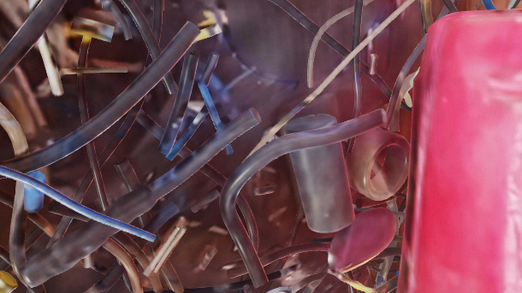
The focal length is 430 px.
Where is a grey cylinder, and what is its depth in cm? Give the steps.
Position in the image: (324, 199)
Edge pixels: (300, 194), (349, 184)
Apparent span = √((349 - 300)² + (194 - 184)²) = 50 px
Actual span ≈ 2.2 cm
Depth = focal length × actual span / apparent span = 430 × 2.2 / 50 = 18.9 cm
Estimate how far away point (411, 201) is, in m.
0.163
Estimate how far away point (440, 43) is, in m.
0.139
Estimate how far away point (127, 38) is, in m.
0.126
